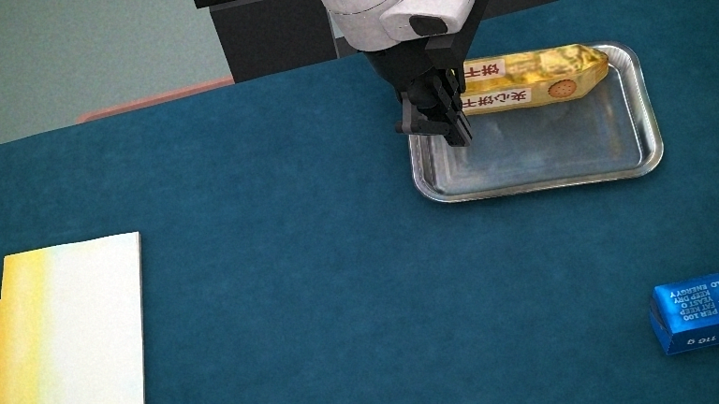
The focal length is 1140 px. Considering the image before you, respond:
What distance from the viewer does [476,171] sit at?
3.932 ft

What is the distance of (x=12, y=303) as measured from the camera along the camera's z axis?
1.18m

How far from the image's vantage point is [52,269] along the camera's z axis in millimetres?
1195

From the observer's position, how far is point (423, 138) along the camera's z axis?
122.7cm

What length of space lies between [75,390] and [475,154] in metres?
0.47

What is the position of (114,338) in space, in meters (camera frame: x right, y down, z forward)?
(-0.244, 0.136, 1.137)

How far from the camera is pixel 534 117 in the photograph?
1228 millimetres

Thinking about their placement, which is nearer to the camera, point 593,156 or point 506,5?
point 593,156

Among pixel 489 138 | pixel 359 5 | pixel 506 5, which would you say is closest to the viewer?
pixel 359 5

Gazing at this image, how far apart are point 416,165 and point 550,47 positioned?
0.21m

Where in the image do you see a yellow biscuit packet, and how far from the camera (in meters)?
(509, 89), 1.201 meters

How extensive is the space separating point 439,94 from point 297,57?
46.3 cm

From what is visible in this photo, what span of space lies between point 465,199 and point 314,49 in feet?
1.35

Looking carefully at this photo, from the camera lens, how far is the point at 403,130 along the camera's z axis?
1.05 metres

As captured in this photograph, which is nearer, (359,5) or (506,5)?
(359,5)

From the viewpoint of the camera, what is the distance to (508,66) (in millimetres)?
1211

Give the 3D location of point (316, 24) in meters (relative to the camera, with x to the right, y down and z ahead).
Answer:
(-0.054, -0.225, 1.446)

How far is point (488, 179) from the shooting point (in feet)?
3.91
